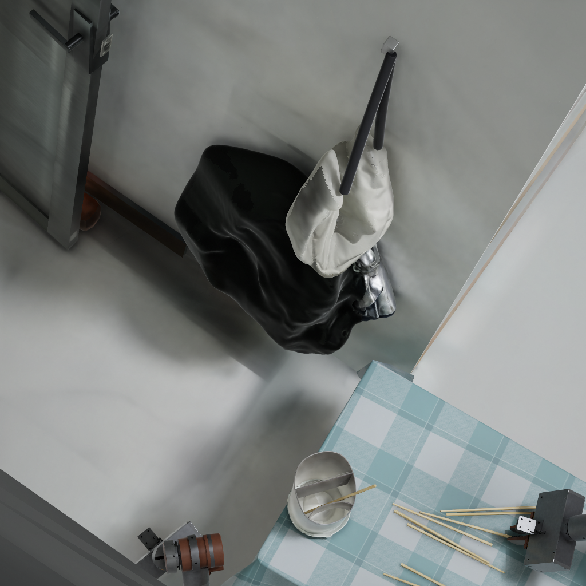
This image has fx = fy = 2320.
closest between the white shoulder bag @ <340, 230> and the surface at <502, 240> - The white shoulder bag @ <340, 230>.
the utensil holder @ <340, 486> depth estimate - 4.3 m.
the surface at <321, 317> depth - 4.4 m.
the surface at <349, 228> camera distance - 4.1 m.
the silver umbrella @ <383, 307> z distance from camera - 4.4 m.
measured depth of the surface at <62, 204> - 4.8 m.
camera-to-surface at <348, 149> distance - 4.1 m.
